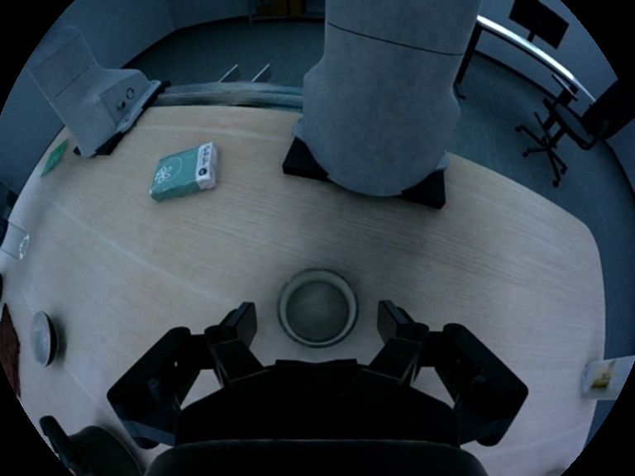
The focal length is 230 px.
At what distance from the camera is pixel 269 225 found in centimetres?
21.7

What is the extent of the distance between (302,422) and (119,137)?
0.471 m

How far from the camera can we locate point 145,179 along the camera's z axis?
24.6 cm

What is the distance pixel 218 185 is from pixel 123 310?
174 mm

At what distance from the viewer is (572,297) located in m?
0.176

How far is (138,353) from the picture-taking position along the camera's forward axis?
16.3cm

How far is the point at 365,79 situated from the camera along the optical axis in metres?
0.130

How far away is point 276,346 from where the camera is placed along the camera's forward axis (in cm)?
17.3

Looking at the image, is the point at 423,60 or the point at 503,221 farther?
the point at 503,221

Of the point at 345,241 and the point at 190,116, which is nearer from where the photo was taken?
the point at 345,241

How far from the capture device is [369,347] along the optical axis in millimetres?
173

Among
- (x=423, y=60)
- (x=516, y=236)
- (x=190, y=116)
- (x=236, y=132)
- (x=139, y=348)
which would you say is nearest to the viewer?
(x=423, y=60)

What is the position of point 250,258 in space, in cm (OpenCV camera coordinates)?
(-6.0, 1.8, 20.4)

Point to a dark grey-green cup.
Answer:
(320, 309)

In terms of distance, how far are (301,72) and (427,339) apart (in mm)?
2030

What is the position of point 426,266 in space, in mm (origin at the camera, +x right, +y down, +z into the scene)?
(101, 26, 200)

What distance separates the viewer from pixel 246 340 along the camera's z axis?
12.0cm

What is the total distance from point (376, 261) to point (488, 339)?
5.50 inches
